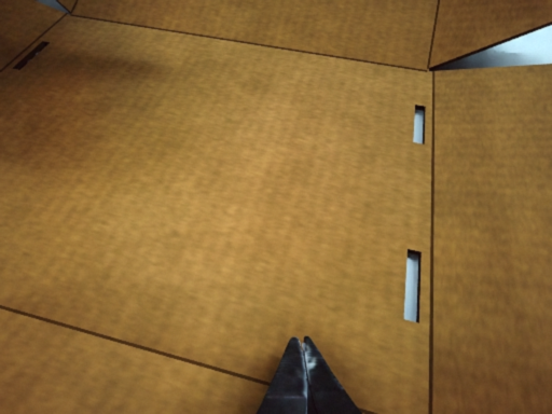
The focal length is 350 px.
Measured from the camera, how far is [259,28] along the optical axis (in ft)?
0.638

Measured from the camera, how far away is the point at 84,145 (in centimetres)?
14.9

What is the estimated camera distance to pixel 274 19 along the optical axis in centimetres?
19.5

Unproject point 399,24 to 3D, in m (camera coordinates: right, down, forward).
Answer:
(0.066, -0.097, 0.189)

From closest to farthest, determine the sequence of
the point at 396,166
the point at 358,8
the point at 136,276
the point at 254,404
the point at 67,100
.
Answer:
the point at 254,404, the point at 136,276, the point at 396,166, the point at 67,100, the point at 358,8

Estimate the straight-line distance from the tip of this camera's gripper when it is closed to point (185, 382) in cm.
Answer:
3.2

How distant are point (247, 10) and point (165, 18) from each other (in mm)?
47

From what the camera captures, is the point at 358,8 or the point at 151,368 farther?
the point at 358,8

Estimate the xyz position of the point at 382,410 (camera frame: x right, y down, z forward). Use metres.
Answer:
(0.029, 0.055, 0.095)

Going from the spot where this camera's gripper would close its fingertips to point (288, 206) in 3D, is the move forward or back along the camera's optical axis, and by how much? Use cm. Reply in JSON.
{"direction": "forward", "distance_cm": 3.6}

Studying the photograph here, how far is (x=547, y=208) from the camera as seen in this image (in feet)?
0.400

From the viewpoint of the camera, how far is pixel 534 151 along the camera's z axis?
137 millimetres

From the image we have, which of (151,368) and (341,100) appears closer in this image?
(151,368)

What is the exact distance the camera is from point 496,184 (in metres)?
0.132

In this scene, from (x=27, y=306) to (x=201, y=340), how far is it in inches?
2.20

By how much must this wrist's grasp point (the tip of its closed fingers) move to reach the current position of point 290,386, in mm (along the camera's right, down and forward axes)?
(-3, 0, -20)

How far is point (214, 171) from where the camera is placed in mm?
141

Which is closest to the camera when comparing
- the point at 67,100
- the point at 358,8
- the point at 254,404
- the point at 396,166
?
the point at 254,404

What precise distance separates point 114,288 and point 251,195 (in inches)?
2.22

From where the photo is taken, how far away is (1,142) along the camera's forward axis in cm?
14.9

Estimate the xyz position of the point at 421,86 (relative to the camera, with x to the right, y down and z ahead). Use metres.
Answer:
(0.071, -0.059, 0.173)

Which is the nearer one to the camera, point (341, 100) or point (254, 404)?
point (254, 404)

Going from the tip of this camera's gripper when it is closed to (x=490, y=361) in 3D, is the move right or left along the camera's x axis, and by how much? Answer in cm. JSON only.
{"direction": "right", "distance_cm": 5.3}

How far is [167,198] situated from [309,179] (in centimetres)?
5.5

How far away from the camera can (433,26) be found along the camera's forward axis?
18.7cm

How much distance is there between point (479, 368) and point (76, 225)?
136 mm

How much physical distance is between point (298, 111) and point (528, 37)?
15.2 centimetres
